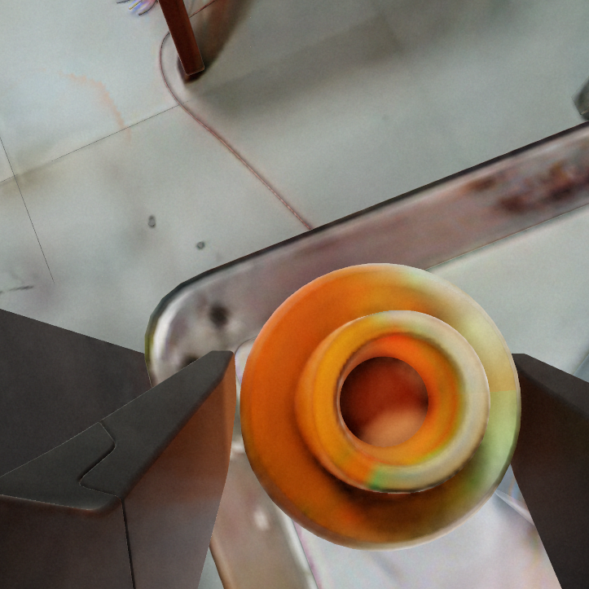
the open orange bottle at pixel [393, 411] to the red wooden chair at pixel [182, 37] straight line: 0.854 m.
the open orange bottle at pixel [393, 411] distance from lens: 0.083 m.
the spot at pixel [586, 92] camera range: 0.864 m.
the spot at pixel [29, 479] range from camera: 0.062 m.
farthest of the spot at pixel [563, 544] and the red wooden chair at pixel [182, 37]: The red wooden chair at pixel [182, 37].
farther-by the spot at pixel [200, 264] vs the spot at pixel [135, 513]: 0.810 m.
